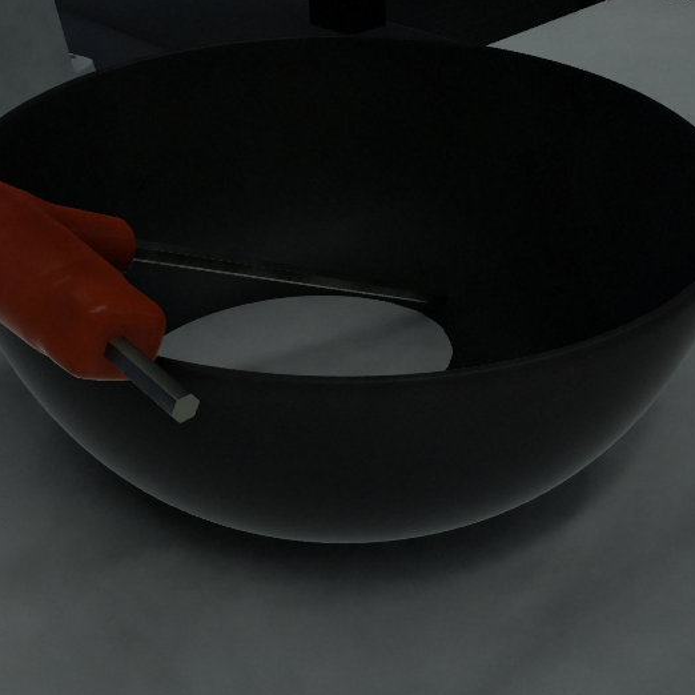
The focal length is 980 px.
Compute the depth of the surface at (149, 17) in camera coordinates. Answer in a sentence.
The surface at (149, 17) appears at a camera distance of 0.813 m.
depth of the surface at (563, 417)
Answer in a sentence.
In this image, the depth of the surface at (563, 417) is roughly 0.167 m.
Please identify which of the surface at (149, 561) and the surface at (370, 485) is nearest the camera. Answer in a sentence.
Of the surface at (149, 561) and the surface at (370, 485), the lower depth value goes to the surface at (370, 485).
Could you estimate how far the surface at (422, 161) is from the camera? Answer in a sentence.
The image puts the surface at (422, 161) at a depth of 0.297 m.
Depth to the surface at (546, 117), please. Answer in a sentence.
Looking through the camera, the surface at (546, 117) is about 0.276 m away.
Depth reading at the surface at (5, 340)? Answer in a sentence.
Looking through the camera, the surface at (5, 340) is about 0.179 m away.
